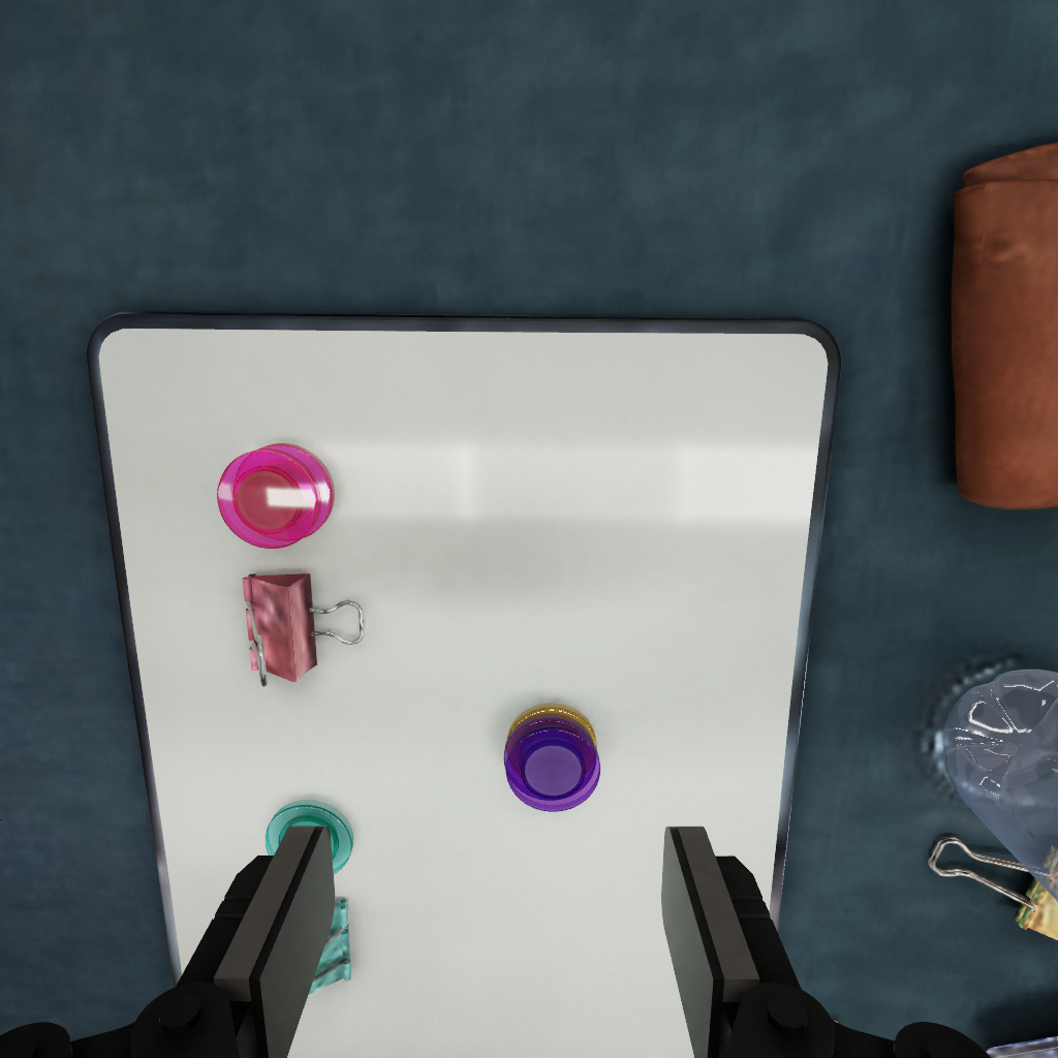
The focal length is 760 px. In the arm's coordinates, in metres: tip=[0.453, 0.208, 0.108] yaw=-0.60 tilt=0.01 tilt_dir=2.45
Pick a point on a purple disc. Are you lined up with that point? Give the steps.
Purple disc: at (560, 765)
Spot straight below the gripper: (515, 638)
Error right in the image ≈ 0.015 m
Error up in the image ≈ -0.034 m
Image right, in the arm's axes = (cos(yaw), sin(yaw)) = (cos(-0.60), sin(-0.60)) = (0.825, -0.565)
Image up, in the arm's axes = (-sin(yaw), cos(yaw)) = (0.565, 0.825)
Move = error right × image right + error up × image up = 0.015 × (0.825, -0.565) + (-0.034) × (0.565, 0.825) = (-0.007, -0.037) m
Target = tip + move = (0.453, 0.208) + (-0.007, -0.037) = (0.446, 0.171) m
Length of the move = √((-0.007)² + (-0.037)²) = 0.038 m
Lined up (within 0.02 m)? 0.038 ≥ 0.02, so no
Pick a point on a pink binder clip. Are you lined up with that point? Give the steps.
Pink binder clip: at (272, 622)
Spot straight below the gripper: (515, 638)
Error right in the image ≈ -0.077 m
Error up in the image ≈ 0.009 m
Image right, in the arm's axes = (cos(yaw), sin(yaw)) = (cos(-0.60), sin(-0.60)) = (0.825, -0.565)
Image up, in the arm's axes = (-sin(yaw), cos(yaw)) = (0.565, 0.825)
Move = error right × image right + error up × image up = -0.077 × (0.825, -0.565) + 0.009 × (0.565, 0.825) = (-0.058, 0.051) m
Target = tip + move = (0.453, 0.208) + (-0.058, 0.051) = (0.395, 0.259) m
Length of the move = √((-0.058)² + 0.051²) = 0.077 m
Lined up (within 0.02 m)? 0.077 ≥ 0.02, so no
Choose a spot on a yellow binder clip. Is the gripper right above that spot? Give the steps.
Yellow binder clip: at (1030, 913)
Spot straight below the gripper: (515, 638)
Error right in the image ≈ 0.184 m
Error up in the image ≈ -0.101 m
Image right, in the arm's axes = (cos(yaw), sin(yaw)) = (cos(-0.60), sin(-0.60)) = (0.825, -0.565)
Image up, in the arm's axes = (-sin(yaw), cos(yaw)) = (0.565, 0.825)
Move = error right × image right + error up × image up = 0.184 × (0.825, -0.565) + (-0.101) × (0.565, 0.825) = (0.095, -0.187) m
Target = tip + move = (0.453, 0.208) + (0.095, -0.187) = (0.548, 0.021) m
Length of the move = √(0.095² + (-0.187)²) = 0.210 m
Lined up (within 0.02 m)? 0.210 ≥ 0.02, so no
